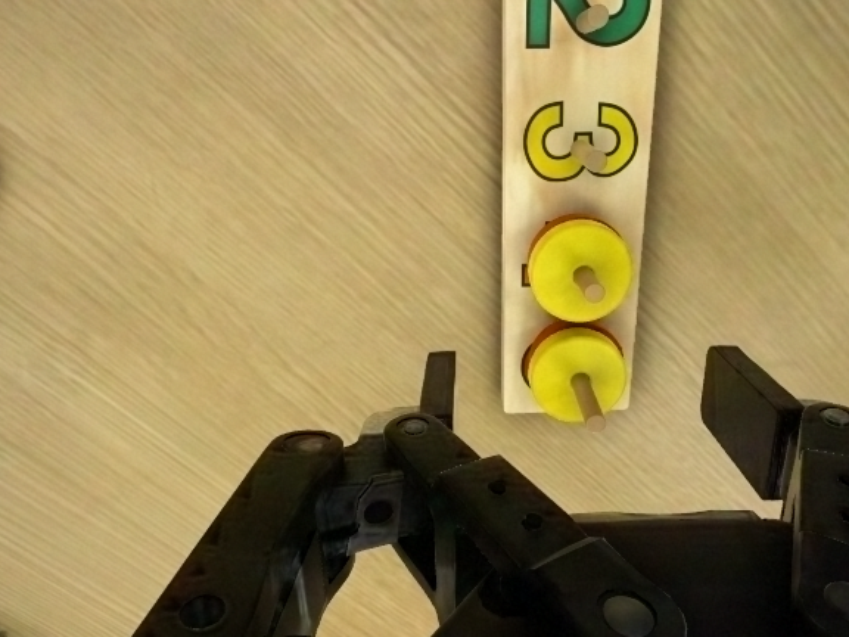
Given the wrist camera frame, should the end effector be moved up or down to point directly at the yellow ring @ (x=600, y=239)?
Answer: Should be up.
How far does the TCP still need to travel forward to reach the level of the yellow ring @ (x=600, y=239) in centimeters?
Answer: Looks like 6.0 cm.
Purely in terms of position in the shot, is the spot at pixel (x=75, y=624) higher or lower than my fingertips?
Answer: The spot at pixel (x=75, y=624) is lower in the shot.
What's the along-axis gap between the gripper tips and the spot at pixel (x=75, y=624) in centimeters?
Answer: Looks like 9.2 cm.
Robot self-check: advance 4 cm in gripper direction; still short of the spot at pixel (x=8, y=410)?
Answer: Yes.
